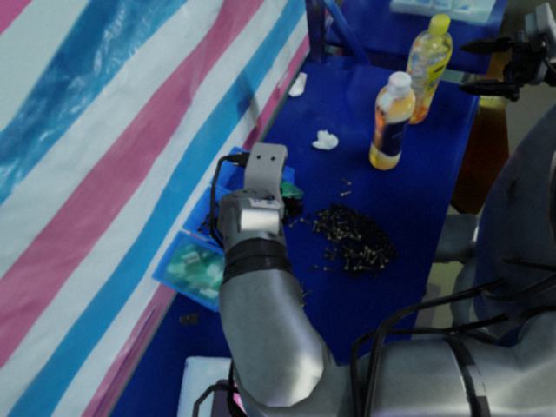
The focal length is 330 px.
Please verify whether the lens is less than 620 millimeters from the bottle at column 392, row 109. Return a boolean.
true
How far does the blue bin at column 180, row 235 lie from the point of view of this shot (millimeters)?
600 millimeters
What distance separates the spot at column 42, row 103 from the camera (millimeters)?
357 millimeters
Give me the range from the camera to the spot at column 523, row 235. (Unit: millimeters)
255 millimeters
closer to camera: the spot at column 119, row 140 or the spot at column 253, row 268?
the spot at column 253, row 268
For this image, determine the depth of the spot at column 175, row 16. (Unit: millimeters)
477 millimeters
